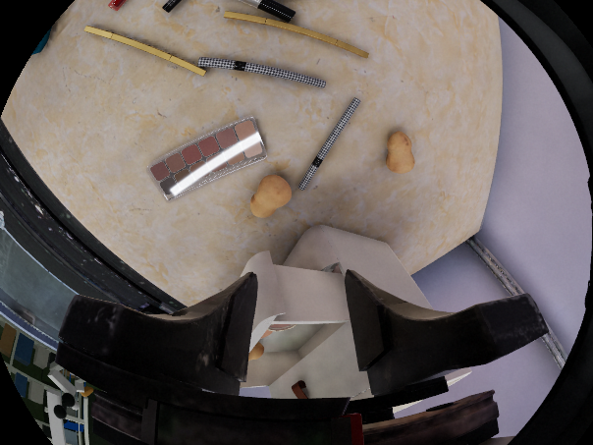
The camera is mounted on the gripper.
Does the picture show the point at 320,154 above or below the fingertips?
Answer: above
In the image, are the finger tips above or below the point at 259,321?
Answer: above
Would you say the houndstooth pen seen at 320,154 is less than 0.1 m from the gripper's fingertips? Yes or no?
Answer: no
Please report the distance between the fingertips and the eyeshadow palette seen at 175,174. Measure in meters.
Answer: 0.179
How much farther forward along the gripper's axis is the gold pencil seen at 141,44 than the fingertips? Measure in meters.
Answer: 0.133
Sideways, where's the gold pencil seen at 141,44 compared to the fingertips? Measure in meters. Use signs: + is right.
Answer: -0.143
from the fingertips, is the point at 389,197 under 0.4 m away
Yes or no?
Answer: yes
